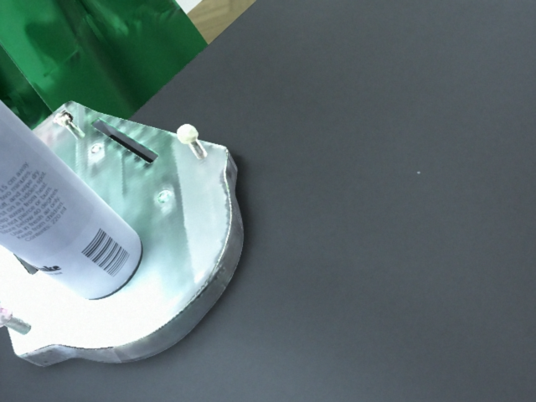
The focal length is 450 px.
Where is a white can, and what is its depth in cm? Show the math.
Position in the image: (84, 246)
Opposite edges: (7, 249), (78, 176)
Span in the image = sqrt((78 - 7)^2 + (249 - 176)^2) = 102 px
True span: about 5.0 cm
Distance = focal length * true span / span in the image = 450 * 5.0 / 102 = 22.1 cm
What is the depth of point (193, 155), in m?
0.326
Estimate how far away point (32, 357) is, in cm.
27.2
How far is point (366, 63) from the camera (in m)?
0.357
